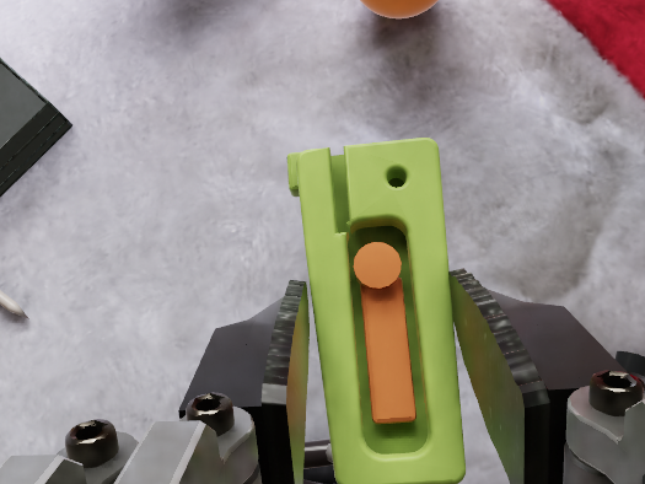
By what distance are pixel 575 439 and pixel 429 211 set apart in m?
0.067

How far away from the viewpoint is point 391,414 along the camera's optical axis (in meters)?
0.124

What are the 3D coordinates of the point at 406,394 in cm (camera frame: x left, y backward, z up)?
(-1.7, -12.4, -3.1)

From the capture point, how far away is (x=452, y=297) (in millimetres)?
125

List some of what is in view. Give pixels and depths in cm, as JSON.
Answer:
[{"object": "lime green toy", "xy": [349, 209], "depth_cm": 13.3}]

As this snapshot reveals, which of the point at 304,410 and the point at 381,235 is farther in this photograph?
the point at 381,235

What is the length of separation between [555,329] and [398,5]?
6.35 inches

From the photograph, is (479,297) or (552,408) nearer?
(552,408)

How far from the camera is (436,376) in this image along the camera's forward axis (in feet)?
0.401

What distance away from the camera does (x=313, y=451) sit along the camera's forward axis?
0.645 feet

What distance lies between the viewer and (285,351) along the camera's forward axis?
8.8 centimetres

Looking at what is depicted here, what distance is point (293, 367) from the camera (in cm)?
9.0

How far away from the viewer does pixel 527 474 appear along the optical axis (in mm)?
80

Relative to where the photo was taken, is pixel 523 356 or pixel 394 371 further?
pixel 394 371

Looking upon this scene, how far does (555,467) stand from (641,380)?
0.140 m

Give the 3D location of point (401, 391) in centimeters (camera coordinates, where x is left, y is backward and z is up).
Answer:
(-1.6, -12.5, -3.0)

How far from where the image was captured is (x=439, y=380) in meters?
0.122

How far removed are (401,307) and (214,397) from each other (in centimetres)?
6.3
